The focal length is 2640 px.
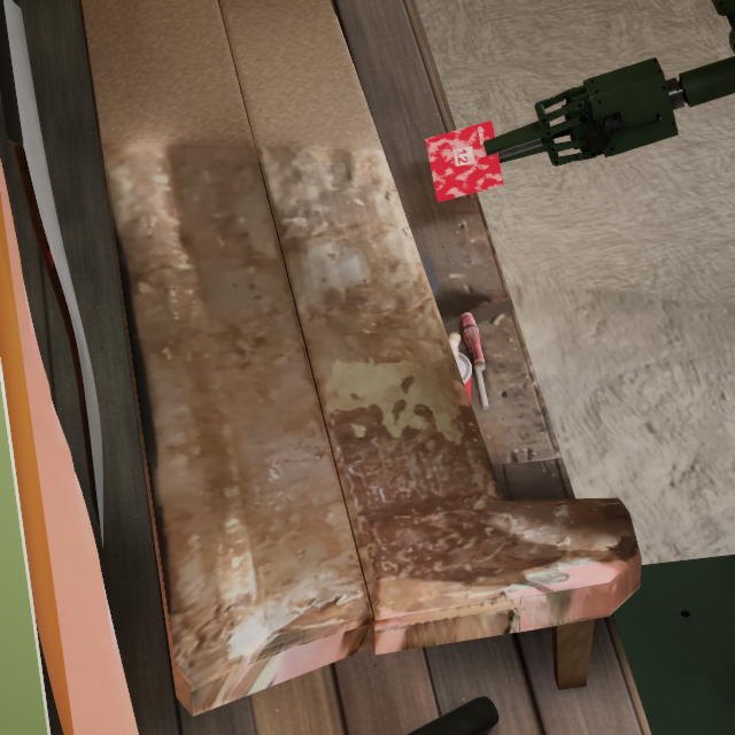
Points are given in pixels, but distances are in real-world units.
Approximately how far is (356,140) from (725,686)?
0.781m

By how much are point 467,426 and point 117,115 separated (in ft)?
2.641

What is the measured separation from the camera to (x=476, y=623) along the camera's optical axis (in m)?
2.463

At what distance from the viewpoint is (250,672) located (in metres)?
2.473

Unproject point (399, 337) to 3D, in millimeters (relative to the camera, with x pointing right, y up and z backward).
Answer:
(33, 32, -2770)

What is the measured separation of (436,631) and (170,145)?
896 mm

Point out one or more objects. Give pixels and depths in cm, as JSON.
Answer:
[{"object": "pink handled screwdriver", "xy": [469, 323], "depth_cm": 306.8}, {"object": "large brown slab", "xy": [238, 153], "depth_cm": 308.5}, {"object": "red box", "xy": [457, 176], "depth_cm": 317.0}]

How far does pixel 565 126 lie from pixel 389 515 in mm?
780

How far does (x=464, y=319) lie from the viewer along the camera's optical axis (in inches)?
121.15

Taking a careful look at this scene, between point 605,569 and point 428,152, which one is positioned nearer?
point 605,569

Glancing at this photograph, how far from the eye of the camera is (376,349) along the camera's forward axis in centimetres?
275.8

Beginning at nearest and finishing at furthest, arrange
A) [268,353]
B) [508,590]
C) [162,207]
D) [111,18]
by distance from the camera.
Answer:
1. [508,590]
2. [268,353]
3. [162,207]
4. [111,18]

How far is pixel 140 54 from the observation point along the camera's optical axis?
3311 mm

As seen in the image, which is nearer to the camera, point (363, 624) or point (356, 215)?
point (363, 624)

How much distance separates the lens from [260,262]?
2.912 meters

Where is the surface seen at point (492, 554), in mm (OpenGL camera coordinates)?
(118, -177, -2495)

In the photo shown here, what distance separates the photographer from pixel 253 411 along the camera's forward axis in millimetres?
2720

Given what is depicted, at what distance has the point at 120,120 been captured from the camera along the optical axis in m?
3.223
